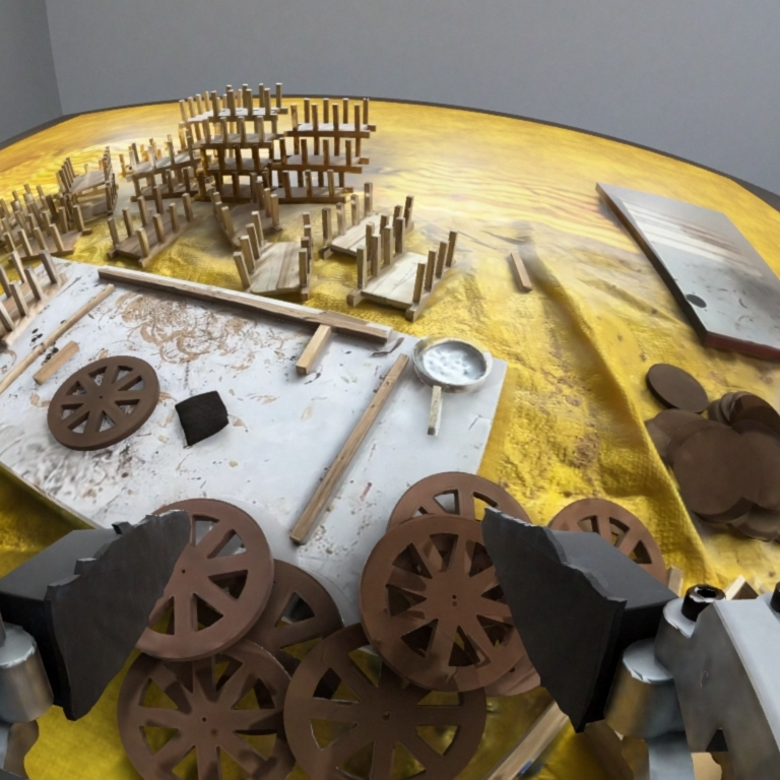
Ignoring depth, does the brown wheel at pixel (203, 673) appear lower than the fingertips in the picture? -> Yes.
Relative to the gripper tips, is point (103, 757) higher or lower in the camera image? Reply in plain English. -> Point (103, 757) is lower in the camera image.
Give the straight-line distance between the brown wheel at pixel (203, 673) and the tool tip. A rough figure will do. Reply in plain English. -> Straight-line range from the fingertips to the brown wheel at pixel (203, 673): 24 cm.
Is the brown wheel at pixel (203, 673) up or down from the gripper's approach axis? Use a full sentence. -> In the gripper frame, pointing straight at the brown wheel at pixel (203, 673) requires the gripper to move down.
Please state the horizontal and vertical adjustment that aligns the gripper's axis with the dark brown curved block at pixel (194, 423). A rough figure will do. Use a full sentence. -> To line the gripper up with the dark brown curved block at pixel (194, 423) in its own frame, it should move 14 cm to the left and 2 cm down.
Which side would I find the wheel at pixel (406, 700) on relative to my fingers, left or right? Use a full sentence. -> With respect to the fingers, the wheel at pixel (406, 700) is located on the right.
